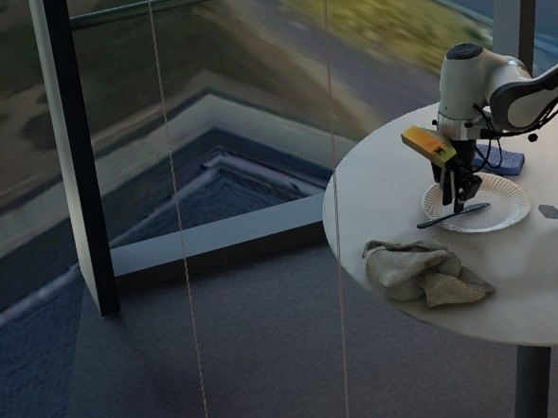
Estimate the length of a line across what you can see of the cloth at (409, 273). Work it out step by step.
Real size ≈ 20.8 cm
Opposite edges: (366, 275), (472, 271)
Size in the image = √((472 - 366)² + (275 - 271)²) = 106 px
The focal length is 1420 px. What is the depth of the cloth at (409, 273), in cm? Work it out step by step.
Depth = focal length × real size / size in the image = 1420 × 20.8 / 106 = 278.6 cm
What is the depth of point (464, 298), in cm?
271.9
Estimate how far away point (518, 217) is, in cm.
292.2
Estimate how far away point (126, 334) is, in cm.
438.1
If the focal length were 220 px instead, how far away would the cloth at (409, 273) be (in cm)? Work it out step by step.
Depth = focal length × real size / size in the image = 220 × 20.8 / 106 = 43.2 cm
